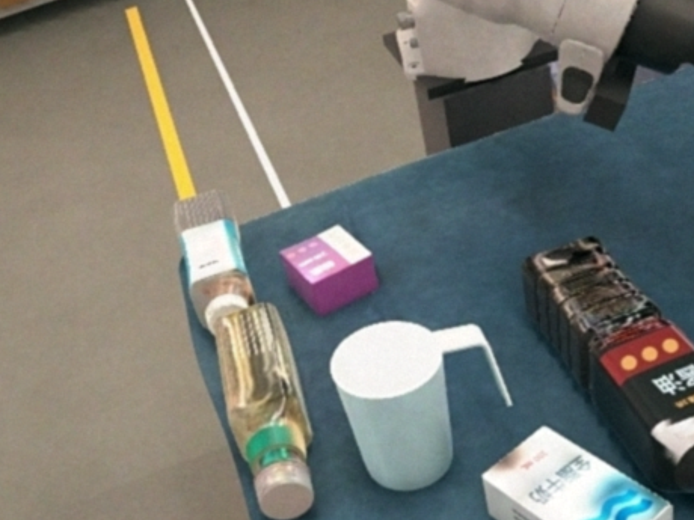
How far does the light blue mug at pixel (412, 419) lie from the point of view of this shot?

66.8 cm

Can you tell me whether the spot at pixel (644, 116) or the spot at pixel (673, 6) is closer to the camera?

the spot at pixel (673, 6)

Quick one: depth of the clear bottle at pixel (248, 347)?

79.6 cm

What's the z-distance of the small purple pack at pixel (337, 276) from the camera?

89.2 cm

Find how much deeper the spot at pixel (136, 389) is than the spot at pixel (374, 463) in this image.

131.4 cm

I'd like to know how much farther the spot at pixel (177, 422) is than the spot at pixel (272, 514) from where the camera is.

121.3 cm

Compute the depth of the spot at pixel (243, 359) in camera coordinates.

78.5 cm

